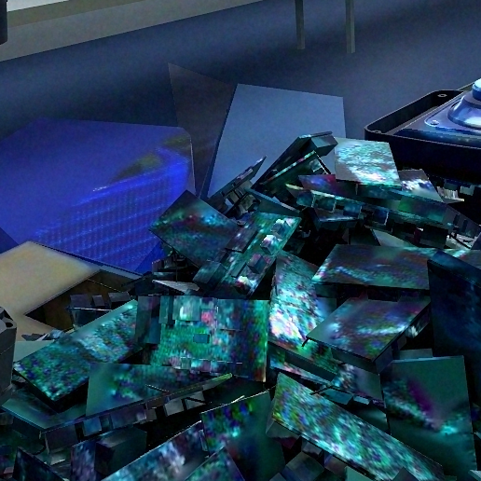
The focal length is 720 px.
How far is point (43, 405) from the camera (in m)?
0.319
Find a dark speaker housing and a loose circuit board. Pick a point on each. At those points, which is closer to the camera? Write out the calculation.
Dark speaker housing: pixel (455, 127), depth ≈ 54.4 cm
Loose circuit board: pixel (185, 321), depth ≈ 33.1 cm
Compare the depths: 33.1 < 54.4
Answer: loose circuit board
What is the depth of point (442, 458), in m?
0.309
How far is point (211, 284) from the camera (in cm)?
35.0
